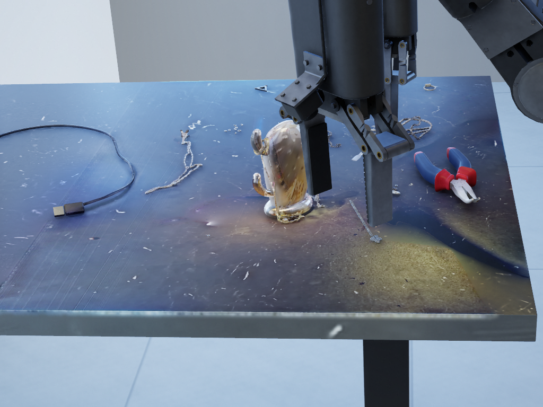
Input: From the camera, how far is the silver necklace at (x=189, y=146)? [metres] Round it. Tell me briefly.
Output: The estimated depth of the silver necklace at (x=189, y=146) from the camera is 1.5 m.
Input: From the camera, how far is the silver rope chain at (x=427, y=129)? [metres] Round it. Tell me briefly.
Output: The estimated depth of the silver rope chain at (x=427, y=129) from the camera is 1.5 m.
Input: From the camera, how far is the black usb cable at (x=79, y=207)? [metres] Round it. Tell me briefly.
Output: The estimated depth of the black usb cable at (x=79, y=207) from the camera is 1.4 m.
Input: From the camera, how far is the gold necklace at (x=285, y=221)? [metres] Round it. Tell me briefly.
Output: The estimated depth of the gold necklace at (x=285, y=221) from the camera is 1.3 m.
